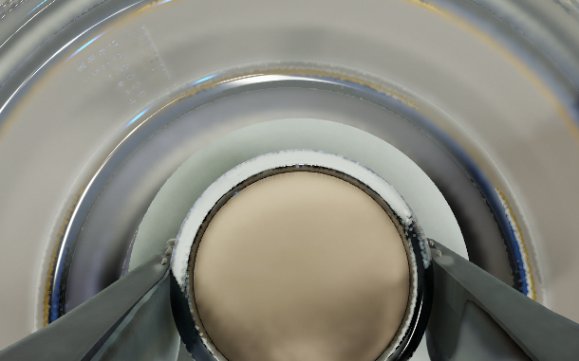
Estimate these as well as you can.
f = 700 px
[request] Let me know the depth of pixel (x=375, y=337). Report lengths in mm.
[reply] 115 millimetres.
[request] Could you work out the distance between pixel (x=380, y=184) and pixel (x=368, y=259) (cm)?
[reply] 1.3 centimetres.
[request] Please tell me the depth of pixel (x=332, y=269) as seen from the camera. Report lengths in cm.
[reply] 11.6 centimetres.
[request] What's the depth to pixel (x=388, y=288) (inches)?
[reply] 4.6 inches.
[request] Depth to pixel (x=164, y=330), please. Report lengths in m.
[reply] 0.116 metres.
